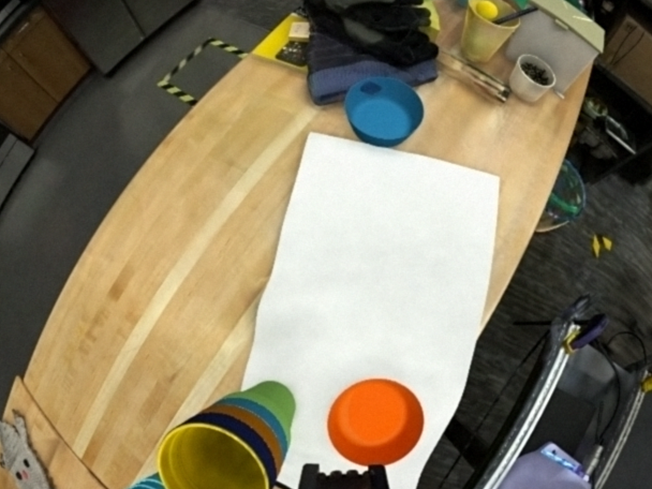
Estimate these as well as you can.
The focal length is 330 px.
What is the forward (approach-axis) distance from the jaw tips to the yellow cup near (197, 468)?
=> Close to 11.6 cm.
Does the yellow cup near (197, 468) appear on the right-hand side relative to the gripper?
=> no
